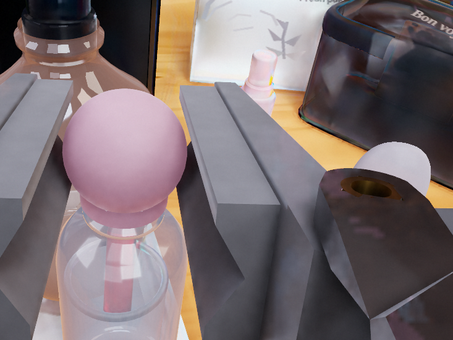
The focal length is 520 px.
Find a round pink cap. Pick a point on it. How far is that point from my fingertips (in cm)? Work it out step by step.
Where the fingertips would meet: at (125, 132), depth ≈ 11.3 cm
Round pink cap: at (135, 164), depth ≈ 9.5 cm
Ahead = object depth - fingertip depth = 9.5 - 11.3 = -1.8 cm
Right of the fingertips ≈ 0.3 cm
Down from the fingertips ≈ 0.7 cm
Total distance = √(ahead² + right² + down²) = √((-1.8)² + 0.3² + 0.7²) = 2.0 cm
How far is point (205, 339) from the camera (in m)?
0.07
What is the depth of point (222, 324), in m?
0.07
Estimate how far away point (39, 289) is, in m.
0.07
